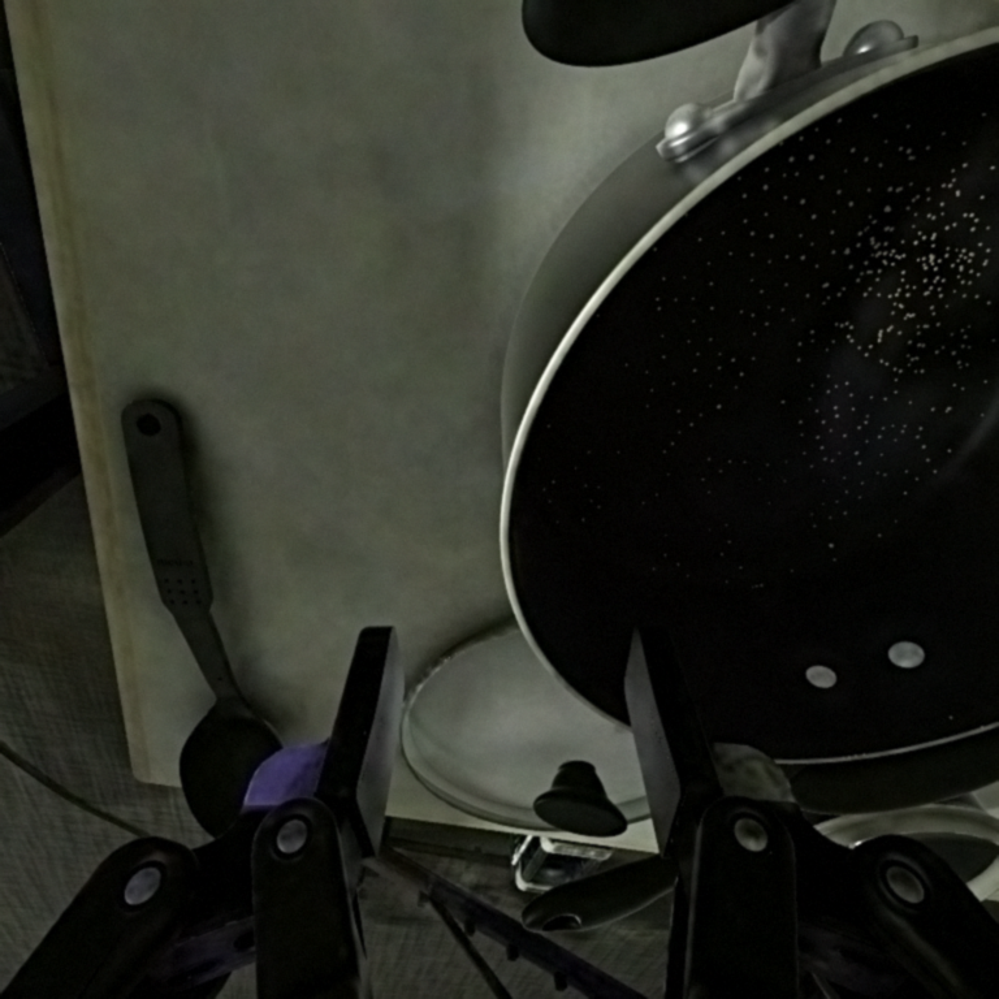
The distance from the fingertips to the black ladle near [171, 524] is 216 mm.
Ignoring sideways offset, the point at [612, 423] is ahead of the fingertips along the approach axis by 146 mm.
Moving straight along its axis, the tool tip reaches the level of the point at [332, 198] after 150 mm.
